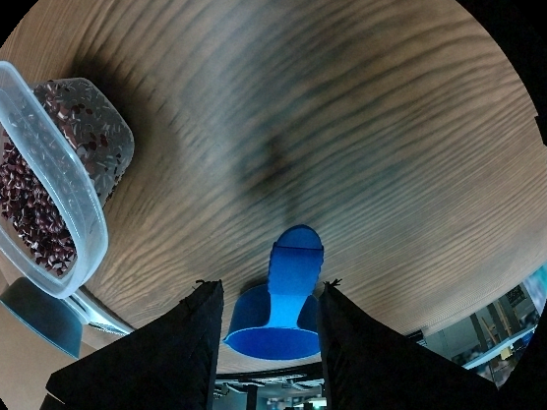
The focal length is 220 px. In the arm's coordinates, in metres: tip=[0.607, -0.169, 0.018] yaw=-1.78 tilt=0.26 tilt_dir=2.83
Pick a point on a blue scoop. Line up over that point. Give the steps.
Blue scoop: at (265, 322)
Where the gripper would land: (273, 273)
Error right in the image ≈ -0.005 m
Error up in the image ≈ -0.061 m
Image right, in the arm's axes = (cos(yaw), sin(yaw)) = (cos(-1.78), sin(-1.78)) = (-0.208, -0.978)
Image up, in the arm's axes = (-sin(yaw), cos(yaw)) = (0.978, -0.208)
Move = error right × image right + error up × image up = -0.005 × (-0.208, -0.978) + (-0.061) × (0.978, -0.208) = (-0.059, 0.018) m
Target = tip + move = (0.607, -0.169) + (-0.059, 0.018) = (0.548, -0.151) m
Length of the move = √((-0.059)² + 0.018²) = 0.062 m
Already lined up (within 0.02 m)? 0.062 ≥ 0.02, so no
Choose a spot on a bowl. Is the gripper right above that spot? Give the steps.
Bowl: at (56, 315)
Where the gripper would land: (273, 273)
Error right in the image ≈ -0.296 m
Error up in the image ≈ -0.127 m
Image right, in the arm's axes = (cos(yaw), sin(yaw)) = (cos(-1.78), sin(-1.78)) = (-0.208, -0.978)
Image up, in the arm's axes = (-sin(yaw), cos(yaw)) = (0.978, -0.208)
Move = error right × image right + error up × image up = -0.296 × (-0.208, -0.978) + (-0.127) × (0.978, -0.208) = (-0.063, 0.316) m
Target = tip + move = (0.607, -0.169) + (-0.063, 0.316) = (0.544, 0.147) m
Length of the move = √((-0.063)² + 0.316²) = 0.322 m
Lined up (within 0.02 m)? 0.322 ≥ 0.02, so no
